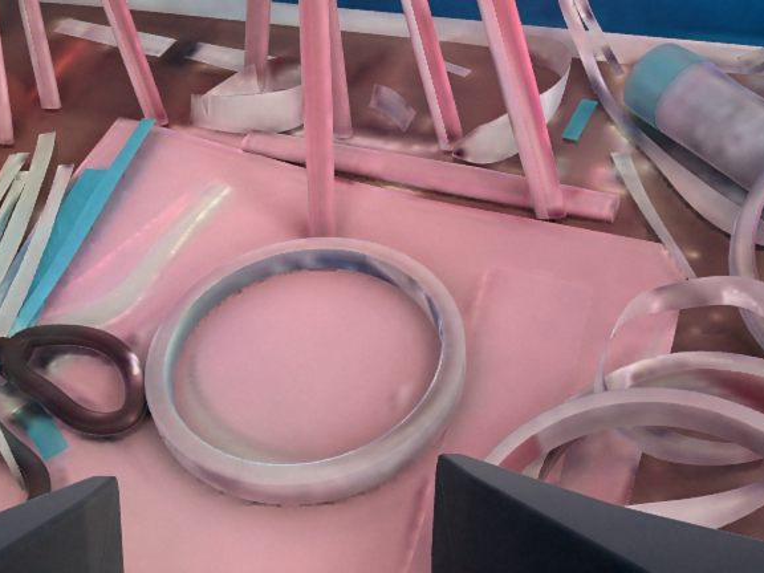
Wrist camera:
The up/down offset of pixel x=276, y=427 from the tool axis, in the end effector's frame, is 6 cm down.
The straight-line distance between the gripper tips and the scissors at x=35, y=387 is 19 cm.
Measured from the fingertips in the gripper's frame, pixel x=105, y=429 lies 5 cm to the left, 6 cm down and 15 cm forward.
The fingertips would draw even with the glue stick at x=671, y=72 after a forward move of 22 cm.
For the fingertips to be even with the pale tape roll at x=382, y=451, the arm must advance 12 cm.
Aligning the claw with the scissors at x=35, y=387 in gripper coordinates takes 7 cm to the left and 6 cm down.
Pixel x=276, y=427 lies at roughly 26 cm from the camera.
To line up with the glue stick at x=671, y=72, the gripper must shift right.
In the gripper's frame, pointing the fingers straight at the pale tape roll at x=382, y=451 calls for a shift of 2 cm to the right and 6 cm down.
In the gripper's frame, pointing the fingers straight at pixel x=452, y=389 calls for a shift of 4 cm to the right and 5 cm down.
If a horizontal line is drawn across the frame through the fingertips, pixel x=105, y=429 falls above it.
